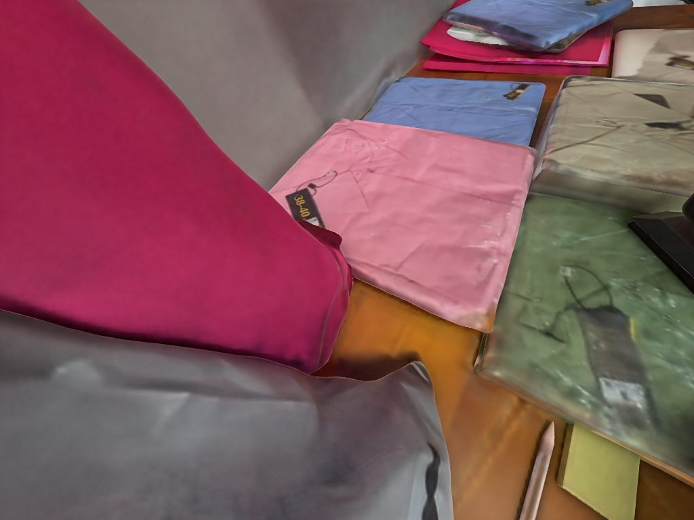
Depth-wise, which is further back, the pen located at (533,486) or the pink mailer bag located at (579,47)?
The pink mailer bag.
what is distance of the pink wrapped shirt located at (409,194) to the camera
Write numbers in words.
Two hundred eighty-four millimetres.
What's the camera's distance to the spot at (74,155)? Write numbers in words.
Seventy-one millimetres.
From the camera, how far is the spot at (299,303)? Write numbers in words.
One hundred fifty-six millimetres.
Report the depth value at the spot at (284,240). Write numbers in words.
One hundred fifty millimetres.
